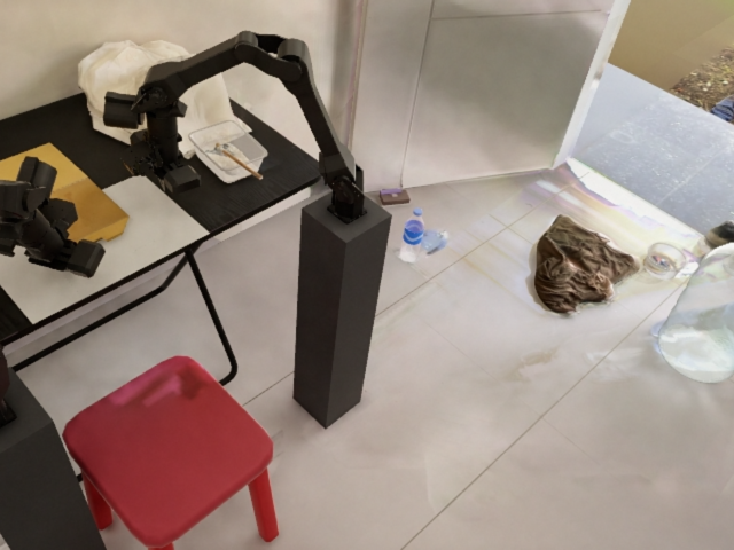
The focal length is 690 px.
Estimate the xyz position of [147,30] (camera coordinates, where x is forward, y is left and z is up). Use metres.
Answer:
(1.744, 0.554, 0.618)

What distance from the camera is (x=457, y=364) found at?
2165mm

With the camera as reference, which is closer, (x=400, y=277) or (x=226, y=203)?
(x=226, y=203)

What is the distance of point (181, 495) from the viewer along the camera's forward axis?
1.33 meters

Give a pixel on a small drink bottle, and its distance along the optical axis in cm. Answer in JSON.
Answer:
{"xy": [418, 226], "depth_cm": 234.3}

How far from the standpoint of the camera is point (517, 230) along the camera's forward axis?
2.65 meters

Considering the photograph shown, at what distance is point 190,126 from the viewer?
1578mm

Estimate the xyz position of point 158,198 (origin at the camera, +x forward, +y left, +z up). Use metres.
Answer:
(1.461, 0.440, 0.161)

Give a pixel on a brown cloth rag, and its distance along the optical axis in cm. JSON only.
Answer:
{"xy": [572, 258], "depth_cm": 251.1}

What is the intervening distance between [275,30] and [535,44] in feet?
3.15

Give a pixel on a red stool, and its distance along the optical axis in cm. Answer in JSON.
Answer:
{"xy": [182, 421], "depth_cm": 144.0}

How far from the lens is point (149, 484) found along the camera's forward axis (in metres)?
1.34

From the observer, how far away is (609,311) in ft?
7.88

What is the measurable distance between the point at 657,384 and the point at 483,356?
1.839ft

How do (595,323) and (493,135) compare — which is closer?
(595,323)

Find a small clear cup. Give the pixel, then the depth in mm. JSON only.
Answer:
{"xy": [674, 259], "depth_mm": 2583}

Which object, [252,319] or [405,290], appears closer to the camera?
[252,319]

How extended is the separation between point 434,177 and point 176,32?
1.25 m

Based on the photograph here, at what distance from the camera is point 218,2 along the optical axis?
1.85 metres

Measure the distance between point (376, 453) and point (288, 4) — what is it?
4.319 feet

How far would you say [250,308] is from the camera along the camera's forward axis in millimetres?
2236
